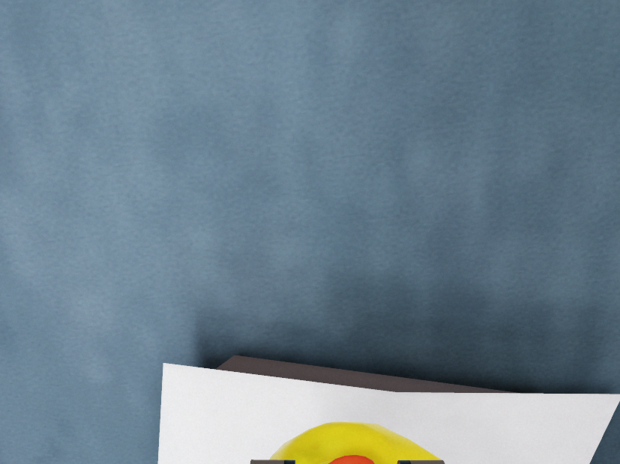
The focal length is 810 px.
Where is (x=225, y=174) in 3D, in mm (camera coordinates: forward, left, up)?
(188, 20, 13)

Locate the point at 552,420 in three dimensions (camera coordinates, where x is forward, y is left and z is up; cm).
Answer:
(19.4, -5.9, -4.6)

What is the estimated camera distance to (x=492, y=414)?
0.193 metres

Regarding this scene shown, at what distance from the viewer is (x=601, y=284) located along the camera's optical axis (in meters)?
0.201

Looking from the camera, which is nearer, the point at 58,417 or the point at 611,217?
the point at 611,217

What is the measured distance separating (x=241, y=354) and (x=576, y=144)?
0.098m

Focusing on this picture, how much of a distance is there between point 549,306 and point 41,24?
137 mm

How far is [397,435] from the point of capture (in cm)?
14.3

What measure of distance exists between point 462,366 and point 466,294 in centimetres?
2.3

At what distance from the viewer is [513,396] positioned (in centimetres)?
19.3

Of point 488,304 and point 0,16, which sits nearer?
point 0,16

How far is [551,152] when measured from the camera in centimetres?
18.5

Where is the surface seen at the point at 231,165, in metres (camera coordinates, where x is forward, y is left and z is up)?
(0.187, 0.018, 0.015)

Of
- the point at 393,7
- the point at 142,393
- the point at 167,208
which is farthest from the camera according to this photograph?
the point at 142,393

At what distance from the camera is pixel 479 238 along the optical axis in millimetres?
195

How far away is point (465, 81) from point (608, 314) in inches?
2.91

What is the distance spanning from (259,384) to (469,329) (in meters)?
0.058

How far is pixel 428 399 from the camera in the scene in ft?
0.629

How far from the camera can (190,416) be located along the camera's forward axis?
18.7cm

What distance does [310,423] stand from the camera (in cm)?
18.9

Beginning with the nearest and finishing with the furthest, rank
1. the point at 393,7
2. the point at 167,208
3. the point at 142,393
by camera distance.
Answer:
the point at 393,7 → the point at 167,208 → the point at 142,393

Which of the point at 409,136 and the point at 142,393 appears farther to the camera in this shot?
the point at 142,393

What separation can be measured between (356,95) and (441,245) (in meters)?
0.043
